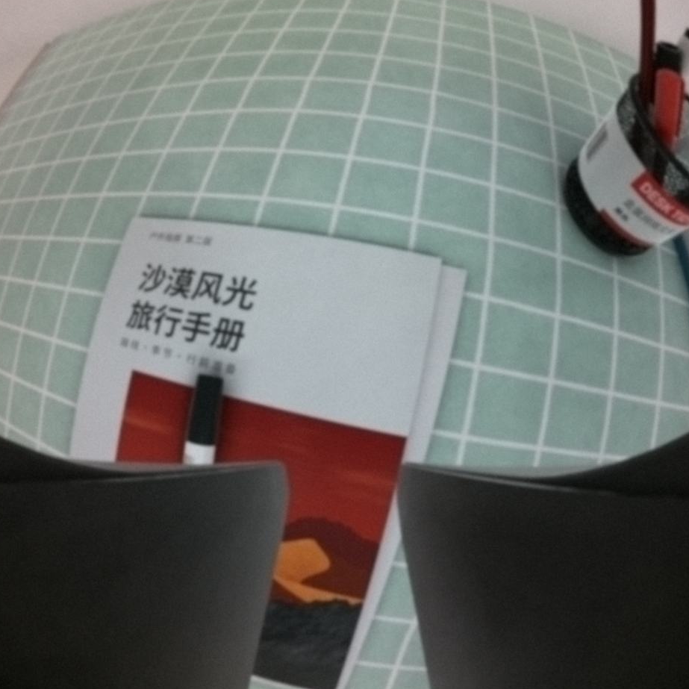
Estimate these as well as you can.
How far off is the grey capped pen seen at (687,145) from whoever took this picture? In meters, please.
The grey capped pen seen at (687,145) is at a depth of 0.126 meters.
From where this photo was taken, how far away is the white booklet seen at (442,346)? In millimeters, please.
Seen from the camera, the white booklet seen at (442,346) lies at a depth of 189 millimeters.
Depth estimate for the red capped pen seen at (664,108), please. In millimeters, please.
The depth of the red capped pen seen at (664,108) is 89 millimeters.
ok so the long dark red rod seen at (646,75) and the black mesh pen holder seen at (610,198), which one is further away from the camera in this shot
Given the long dark red rod seen at (646,75) and the black mesh pen holder seen at (610,198), the farther one from the lens is the black mesh pen holder.
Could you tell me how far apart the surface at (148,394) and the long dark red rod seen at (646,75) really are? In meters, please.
Going straight from the surface at (148,394) to the long dark red rod seen at (646,75) covers 0.323 meters.
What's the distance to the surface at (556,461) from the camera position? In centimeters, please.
The distance from the camera to the surface at (556,461) is 17.7 centimeters.
